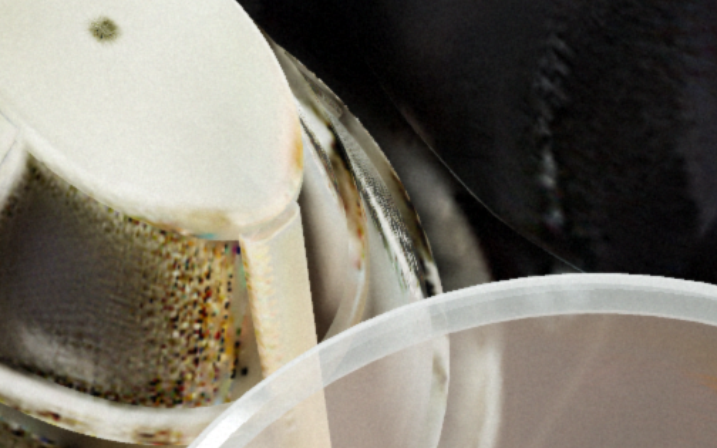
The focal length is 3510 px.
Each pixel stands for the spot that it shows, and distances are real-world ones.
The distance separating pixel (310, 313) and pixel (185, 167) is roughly 3.2 centimetres.
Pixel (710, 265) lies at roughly 56.0 centimetres from the camera.
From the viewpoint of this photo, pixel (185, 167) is 45.9 centimetres away.
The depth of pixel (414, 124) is 57.5 centimetres.
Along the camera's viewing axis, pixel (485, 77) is 55.6 centimetres out.
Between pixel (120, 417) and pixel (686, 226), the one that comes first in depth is pixel (120, 417).
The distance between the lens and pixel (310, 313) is 47.8 centimetres.
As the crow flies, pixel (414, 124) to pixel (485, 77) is 2.3 centimetres.
